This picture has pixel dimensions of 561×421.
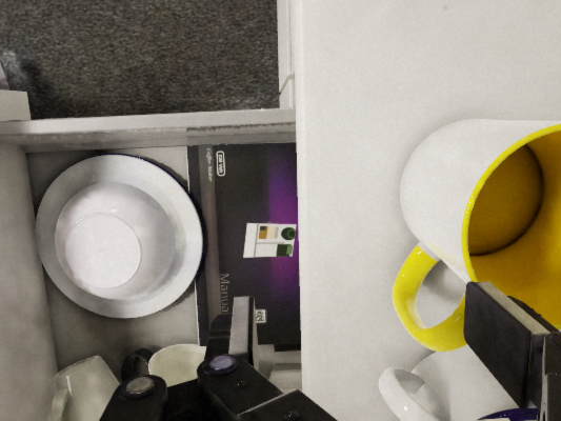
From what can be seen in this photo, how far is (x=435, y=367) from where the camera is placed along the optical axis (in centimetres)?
28.2

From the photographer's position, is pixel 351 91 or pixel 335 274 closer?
pixel 351 91

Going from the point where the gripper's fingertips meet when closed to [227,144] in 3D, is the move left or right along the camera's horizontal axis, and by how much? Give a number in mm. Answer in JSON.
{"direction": "left", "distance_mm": 77}

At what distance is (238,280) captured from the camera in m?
0.49

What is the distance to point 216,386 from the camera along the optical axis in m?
0.10

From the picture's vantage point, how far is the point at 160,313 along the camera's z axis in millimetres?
500

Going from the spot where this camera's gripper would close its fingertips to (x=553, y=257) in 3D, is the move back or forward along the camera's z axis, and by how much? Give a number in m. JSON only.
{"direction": "forward", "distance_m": 0.072}

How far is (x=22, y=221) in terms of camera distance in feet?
1.49

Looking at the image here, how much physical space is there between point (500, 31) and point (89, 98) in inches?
41.44

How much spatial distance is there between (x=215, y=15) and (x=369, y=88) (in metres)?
0.94

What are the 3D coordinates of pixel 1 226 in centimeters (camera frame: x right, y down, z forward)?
(-24.5, 1.4, 41.9)

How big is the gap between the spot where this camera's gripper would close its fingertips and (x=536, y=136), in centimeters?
9.0

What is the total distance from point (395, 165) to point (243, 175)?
21.6 cm

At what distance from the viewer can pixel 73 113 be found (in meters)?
1.14

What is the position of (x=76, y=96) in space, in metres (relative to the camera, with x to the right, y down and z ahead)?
(-0.483, -0.270, 1.130)

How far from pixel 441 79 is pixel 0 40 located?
115.8cm

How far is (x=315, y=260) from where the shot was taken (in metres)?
0.29

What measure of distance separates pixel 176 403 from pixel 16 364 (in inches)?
15.79

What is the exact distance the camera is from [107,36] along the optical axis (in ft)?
3.62

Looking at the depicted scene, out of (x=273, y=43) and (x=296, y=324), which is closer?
(x=296, y=324)

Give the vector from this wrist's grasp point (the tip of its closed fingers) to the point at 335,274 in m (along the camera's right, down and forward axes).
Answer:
(0.007, 0.005, 0.121)

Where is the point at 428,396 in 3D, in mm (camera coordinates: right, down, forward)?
(82, 102, 268)

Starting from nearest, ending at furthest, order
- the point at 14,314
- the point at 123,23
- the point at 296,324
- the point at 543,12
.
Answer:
the point at 543,12, the point at 14,314, the point at 296,324, the point at 123,23

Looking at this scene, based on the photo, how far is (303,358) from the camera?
0.995 feet

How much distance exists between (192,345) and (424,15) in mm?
386

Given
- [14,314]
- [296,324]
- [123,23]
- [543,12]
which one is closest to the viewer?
[543,12]

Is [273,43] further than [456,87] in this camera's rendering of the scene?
Yes
